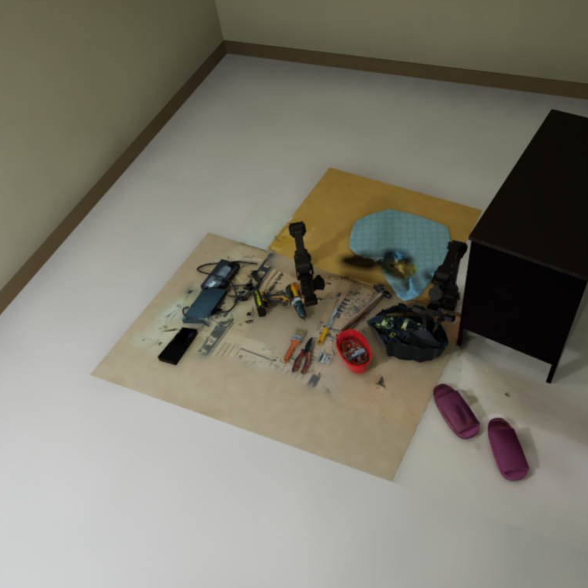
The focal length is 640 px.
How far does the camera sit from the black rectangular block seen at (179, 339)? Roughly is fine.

Relative to the camera, the black rectangular block seen at (179, 339) sits at a depth of 3.2 meters.

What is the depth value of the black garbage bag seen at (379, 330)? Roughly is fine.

From where the picture was taken, the black garbage bag seen at (379, 330) is about 3.0 meters away.

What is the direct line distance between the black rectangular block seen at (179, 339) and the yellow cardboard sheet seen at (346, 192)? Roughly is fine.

The distance from the black rectangular block seen at (179, 339) to the yellow cardboard sheet seen at (346, 192) is 1.4 meters.

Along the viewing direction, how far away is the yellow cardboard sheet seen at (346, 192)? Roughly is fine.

Relative to the camera, the yellow cardboard sheet seen at (346, 192) sits at a depth of 3.8 meters.

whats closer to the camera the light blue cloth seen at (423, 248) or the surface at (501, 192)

Between the light blue cloth seen at (423, 248) and the surface at (501, 192), the one that comes first in depth is the surface at (501, 192).

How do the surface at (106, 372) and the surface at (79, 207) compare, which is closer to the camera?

Of the surface at (106, 372) and the surface at (79, 207), the lower depth value goes to the surface at (106, 372).

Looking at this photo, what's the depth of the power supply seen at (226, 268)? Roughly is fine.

From the look of it, the power supply seen at (226, 268) is 3.5 meters from the camera.

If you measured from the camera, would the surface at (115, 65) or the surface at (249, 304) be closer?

Checking the surface at (115, 65) against the surface at (249, 304), the one with less depth is the surface at (249, 304).

